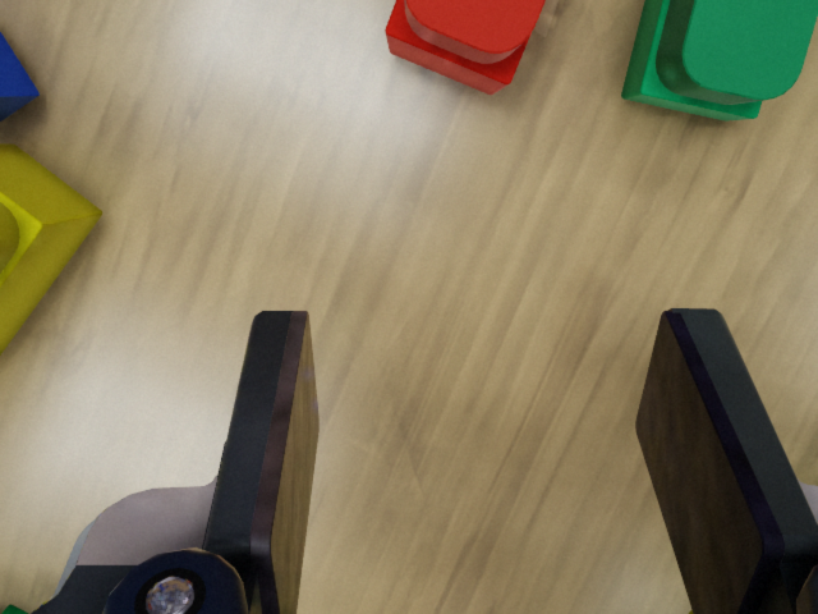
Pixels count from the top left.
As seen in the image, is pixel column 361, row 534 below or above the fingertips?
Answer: Below.
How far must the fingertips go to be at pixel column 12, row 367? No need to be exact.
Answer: 18 cm.
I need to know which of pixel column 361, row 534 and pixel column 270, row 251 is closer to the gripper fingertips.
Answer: Pixel column 270, row 251.
